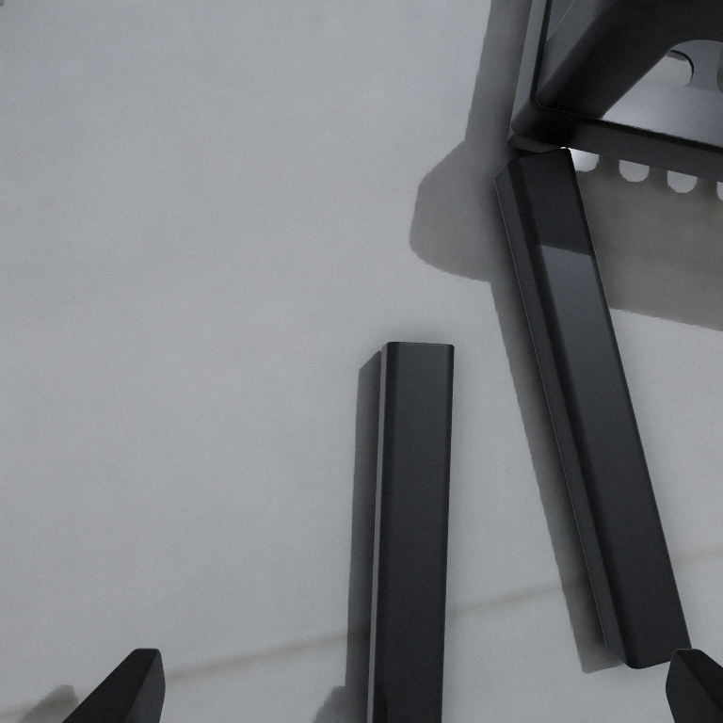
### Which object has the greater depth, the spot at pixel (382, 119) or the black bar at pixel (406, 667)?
The farther one is the spot at pixel (382, 119).

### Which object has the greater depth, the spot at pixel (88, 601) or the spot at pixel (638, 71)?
The farther one is the spot at pixel (88, 601).

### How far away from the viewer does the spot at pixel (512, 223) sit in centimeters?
Estimated at 23.5 cm.

